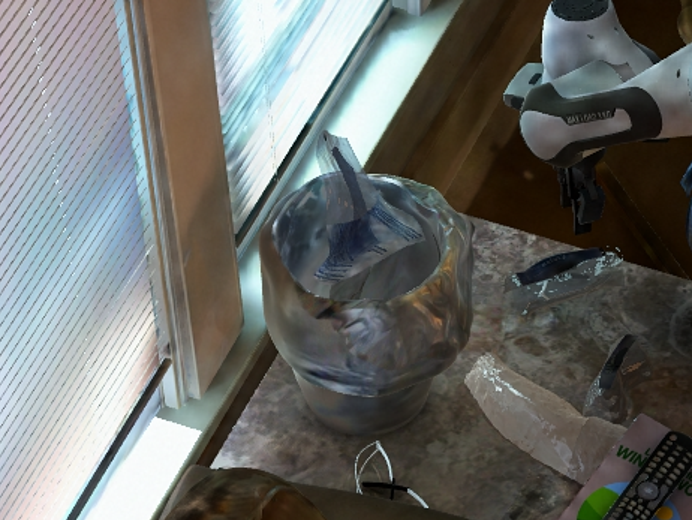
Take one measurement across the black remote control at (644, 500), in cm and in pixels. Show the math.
Real size ~ 4.8 cm
Edges: (626, 487), (658, 510)
Size in the image = sqrt((658 - 626)**2 + (510 - 487)**2) = 39 px
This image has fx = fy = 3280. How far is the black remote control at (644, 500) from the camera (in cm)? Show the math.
Distance from the camera = focal length * real size / size in the image = 3280 * 4.8 / 39 = 403.7 cm
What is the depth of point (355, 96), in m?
4.529
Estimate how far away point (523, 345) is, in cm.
415.5
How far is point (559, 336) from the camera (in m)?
4.163
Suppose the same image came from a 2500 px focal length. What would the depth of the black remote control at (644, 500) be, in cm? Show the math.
Distance from the camera = focal length * real size / size in the image = 2500 * 4.8 / 39 = 307.7 cm
